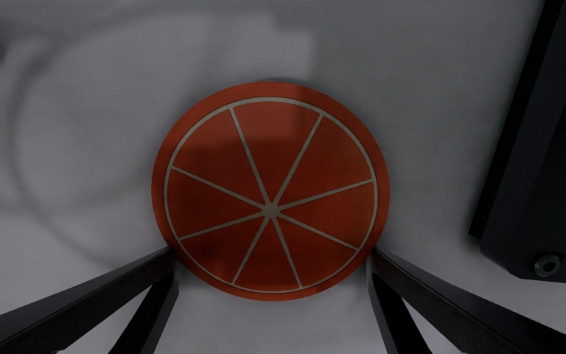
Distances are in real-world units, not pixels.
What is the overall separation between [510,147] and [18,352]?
15.6 cm

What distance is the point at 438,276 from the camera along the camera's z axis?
0.317 ft

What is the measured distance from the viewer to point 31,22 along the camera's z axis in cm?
7.3

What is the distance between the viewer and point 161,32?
0.074 metres

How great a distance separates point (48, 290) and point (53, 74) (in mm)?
104

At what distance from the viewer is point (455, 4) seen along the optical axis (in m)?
0.073

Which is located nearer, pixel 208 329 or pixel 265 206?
pixel 265 206

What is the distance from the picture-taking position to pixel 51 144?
8.3 centimetres

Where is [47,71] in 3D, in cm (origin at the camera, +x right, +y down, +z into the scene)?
(-9.4, -4.2, 7.7)

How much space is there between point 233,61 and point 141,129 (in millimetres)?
48

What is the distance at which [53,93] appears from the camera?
0.258ft

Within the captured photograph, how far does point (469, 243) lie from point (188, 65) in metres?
0.150

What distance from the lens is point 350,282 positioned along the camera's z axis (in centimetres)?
9.7

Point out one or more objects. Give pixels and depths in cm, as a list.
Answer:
- orange coaster (238,181): 7.7 cm

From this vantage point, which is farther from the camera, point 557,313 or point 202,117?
point 557,313

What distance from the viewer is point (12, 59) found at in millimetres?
76

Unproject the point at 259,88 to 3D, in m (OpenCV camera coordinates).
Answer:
(-0.008, -0.031, 0.067)
